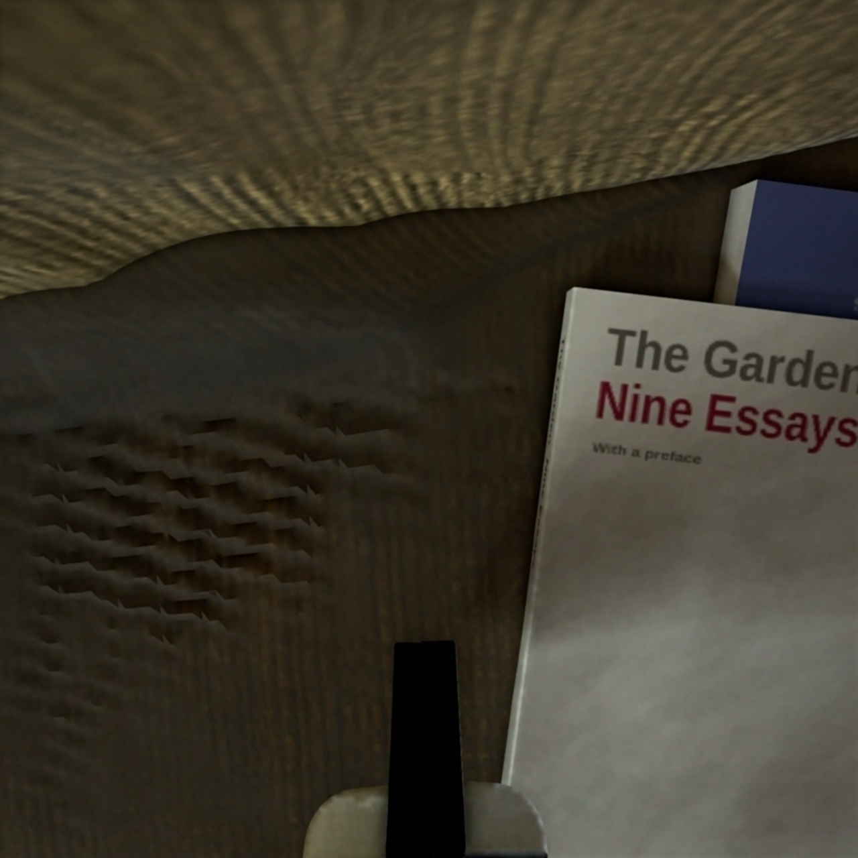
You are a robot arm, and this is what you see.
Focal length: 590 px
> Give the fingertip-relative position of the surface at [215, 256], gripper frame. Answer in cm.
left by 4.3 cm, up by 7.3 cm, forward by 4.3 cm
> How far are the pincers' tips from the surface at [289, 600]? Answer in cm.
approx. 4.1 cm
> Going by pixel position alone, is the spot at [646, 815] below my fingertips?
yes
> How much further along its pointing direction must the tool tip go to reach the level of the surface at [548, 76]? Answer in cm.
approx. 1.6 cm
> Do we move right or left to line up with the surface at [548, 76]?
right
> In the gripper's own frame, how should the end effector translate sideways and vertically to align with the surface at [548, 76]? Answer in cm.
right by 1.7 cm, up by 10.4 cm
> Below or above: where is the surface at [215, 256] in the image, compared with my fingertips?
above
